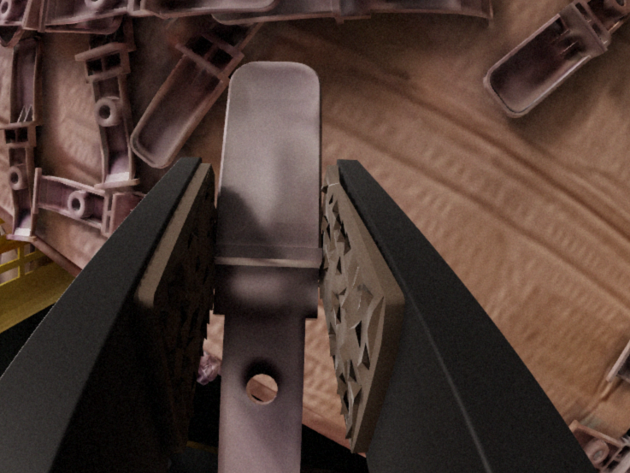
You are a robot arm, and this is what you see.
Measured in 3D, the distance from point column 207, row 144 to the clip at column 279, row 286 is 96 mm.
The distance between the lens and the clip at column 279, row 286 is 81 mm.
Between point column 135, row 146 and point column 203, row 9, the one more in the foreground is point column 203, row 9.
The range offset of point column 207, row 144 beyond point column 458, row 359 is 128 mm.
In this image, the depth of point column 307, row 391 is roughly 170 mm.
The 3D distance between point column 203, row 9 and point column 135, row 146 comes to 60 mm.
The depth of point column 103, row 108 is 149 mm.
The direct distance between point column 458, row 359 and point column 103, row 108 works out to 164 mm.
